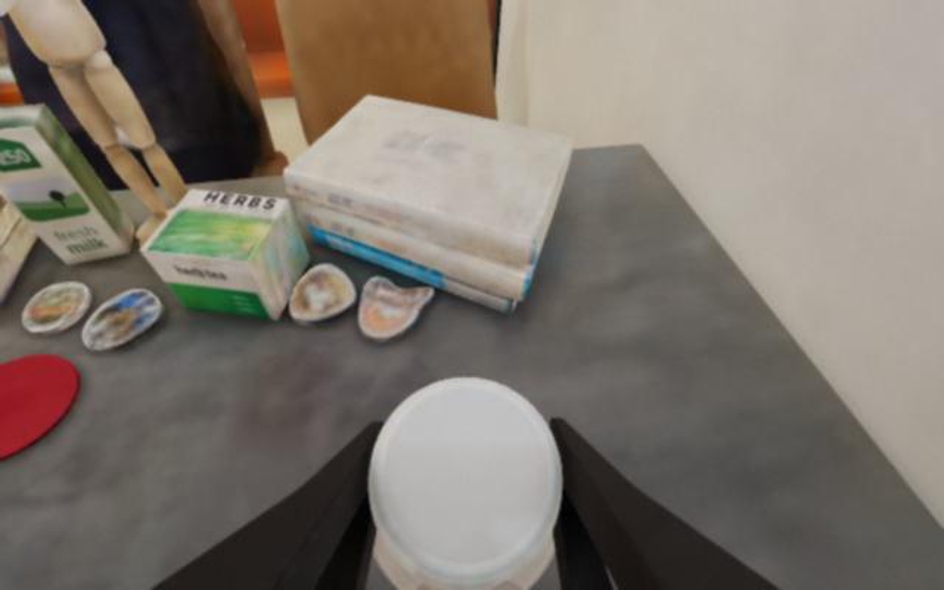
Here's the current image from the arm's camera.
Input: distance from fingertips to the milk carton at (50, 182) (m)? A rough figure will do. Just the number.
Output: 0.44
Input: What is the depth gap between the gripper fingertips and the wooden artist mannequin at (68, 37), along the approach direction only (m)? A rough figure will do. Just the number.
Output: 0.24
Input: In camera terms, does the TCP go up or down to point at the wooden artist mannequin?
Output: up
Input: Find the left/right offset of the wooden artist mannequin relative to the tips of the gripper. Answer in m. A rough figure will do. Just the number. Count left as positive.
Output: 0.26
